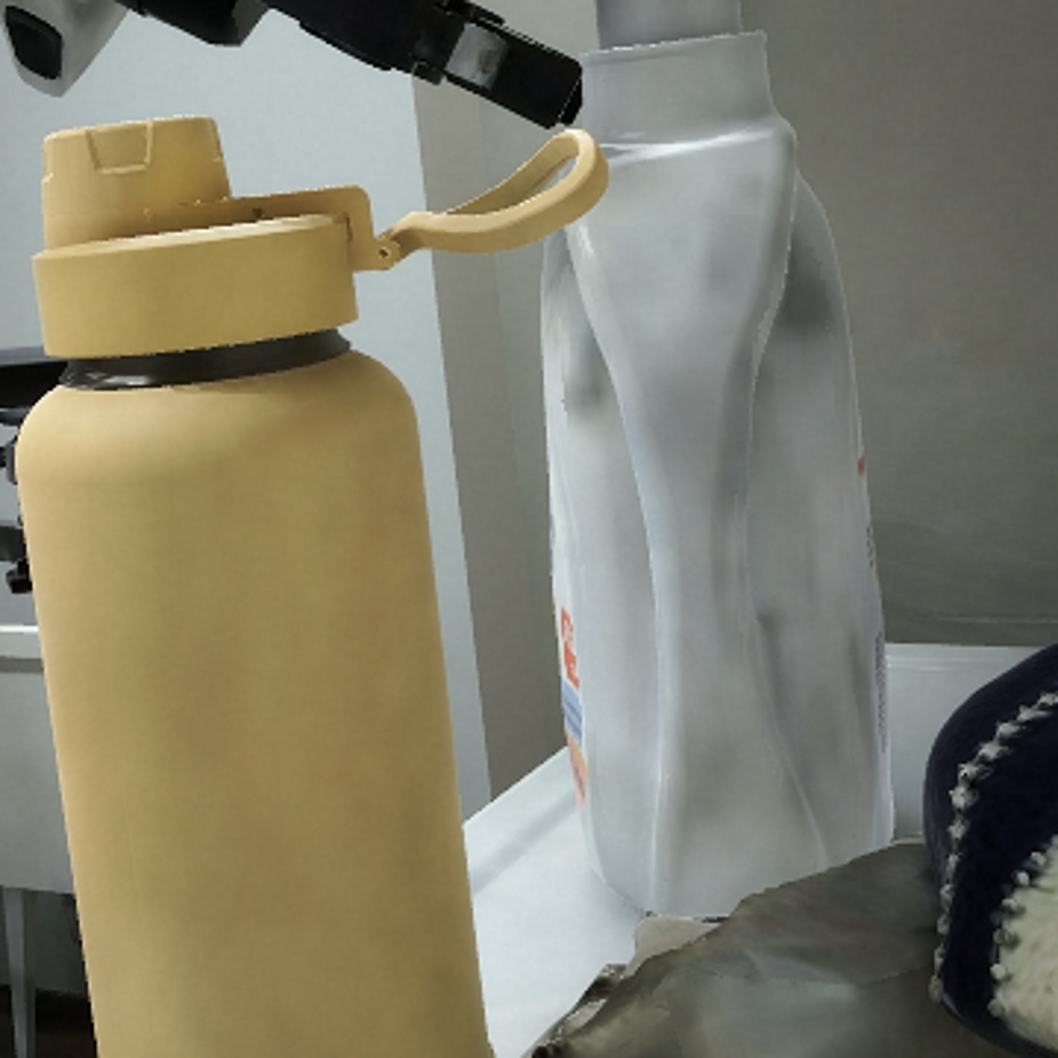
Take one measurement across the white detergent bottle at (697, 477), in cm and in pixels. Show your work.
Physical size ≈ 9.7 cm
Opposite edges: (549, 490), (863, 463)
Size in the image = √((863 - 549)² + (490 - 463)²) = 315 px
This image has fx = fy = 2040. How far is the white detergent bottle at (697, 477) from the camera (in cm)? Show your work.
Distance = focal length · physical size / size in the image = 2040 · 9.7 / 315 = 62.8 cm
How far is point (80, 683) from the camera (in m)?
0.438
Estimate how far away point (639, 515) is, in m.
0.636
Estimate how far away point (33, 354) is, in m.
1.208
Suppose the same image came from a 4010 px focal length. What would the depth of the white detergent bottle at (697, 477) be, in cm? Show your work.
Distance = focal length · physical size / size in the image = 4010 · 9.7 / 315 = 123.5 cm
